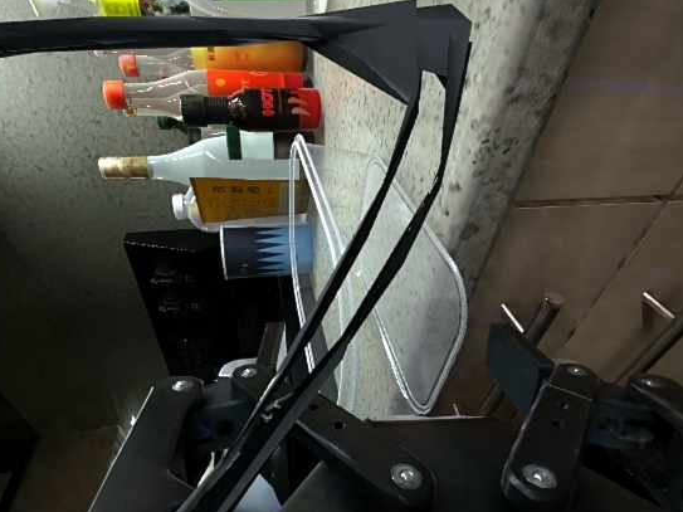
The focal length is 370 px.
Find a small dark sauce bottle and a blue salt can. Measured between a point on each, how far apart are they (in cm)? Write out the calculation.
Small dark sauce bottle: at (224, 111), depth ~ 41.6 cm
Blue salt can: at (274, 240), depth ~ 57.1 cm
Offset in the image plane ~ 12.6 cm
Depth offset = 57.1 - 41.6 = 15.5 cm
Straight-line distance = sqrt(offset in the image plane**2 + depth offset**2) = sqrt(12.6**2 + 15.5**2) = 20.0 cm
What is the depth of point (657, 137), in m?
0.201
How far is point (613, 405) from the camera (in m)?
0.108
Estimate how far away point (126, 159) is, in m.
0.506
